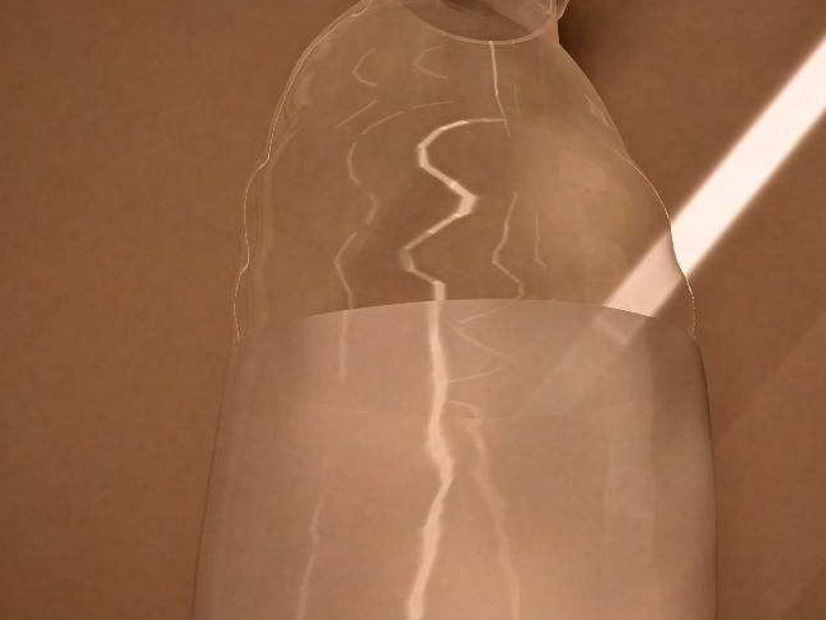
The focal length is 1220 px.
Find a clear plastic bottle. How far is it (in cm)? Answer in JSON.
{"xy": [464, 526], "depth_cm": 12.9}
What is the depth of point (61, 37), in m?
0.221
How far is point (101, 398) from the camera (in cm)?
20.5
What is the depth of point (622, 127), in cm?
20.1
